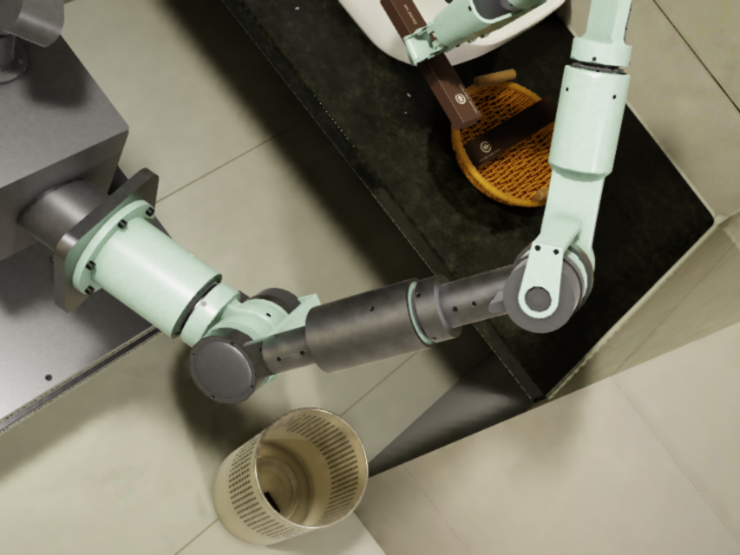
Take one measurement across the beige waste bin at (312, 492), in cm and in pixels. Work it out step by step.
Actual size: about 21.3 cm
Edge pixels: (256, 435), (326, 527)
Size in the image = sqrt((326 - 256)^2 + (527 - 435)^2) = 116 px
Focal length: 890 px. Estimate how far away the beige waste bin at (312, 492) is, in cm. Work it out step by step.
Distance from the camera = focal length * actual size / size in the image = 890 * 21.3 / 116 = 163.4 cm
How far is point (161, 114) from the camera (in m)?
1.975
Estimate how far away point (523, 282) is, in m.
0.786
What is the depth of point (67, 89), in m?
0.993
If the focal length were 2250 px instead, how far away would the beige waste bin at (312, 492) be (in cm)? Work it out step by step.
Distance from the camera = focal length * actual size / size in the image = 2250 * 21.3 / 116 = 413.1 cm
